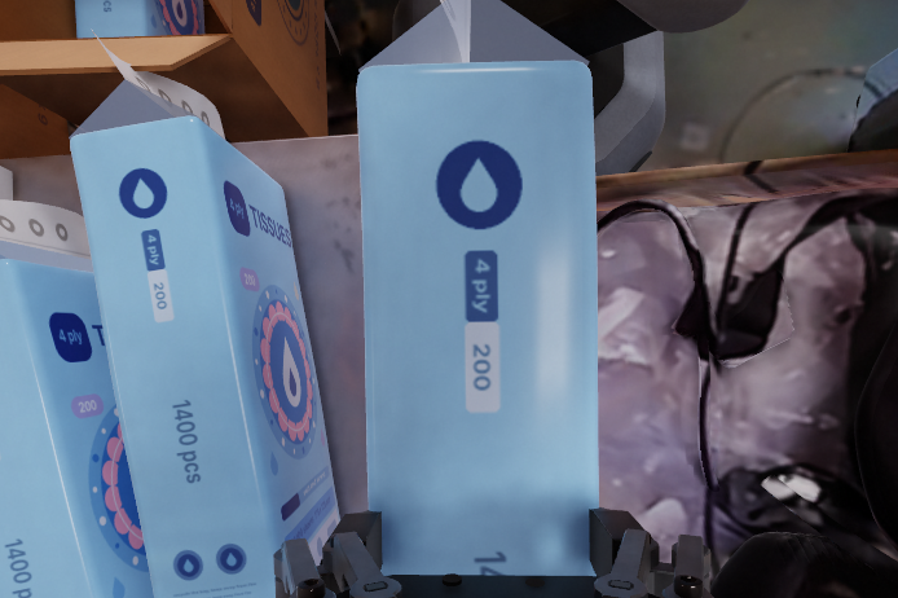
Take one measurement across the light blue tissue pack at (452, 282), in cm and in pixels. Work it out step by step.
Actual size: about 8.2 cm
Edges: (363, 285), (597, 279)
Apparent size = sqrt((597 - 363)^2 + (285 - 279)^2) = 234 px
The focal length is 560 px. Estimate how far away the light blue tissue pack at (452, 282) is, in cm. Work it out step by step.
Distance = focal length * actual size / apparent size = 560 * 8.2 / 234 = 19.6 cm
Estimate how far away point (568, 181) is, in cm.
19.2
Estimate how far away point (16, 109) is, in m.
0.730
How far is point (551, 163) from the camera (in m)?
0.192
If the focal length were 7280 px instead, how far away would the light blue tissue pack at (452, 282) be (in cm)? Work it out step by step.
Distance = focal length * actual size / apparent size = 7280 * 8.2 / 234 = 255.1 cm
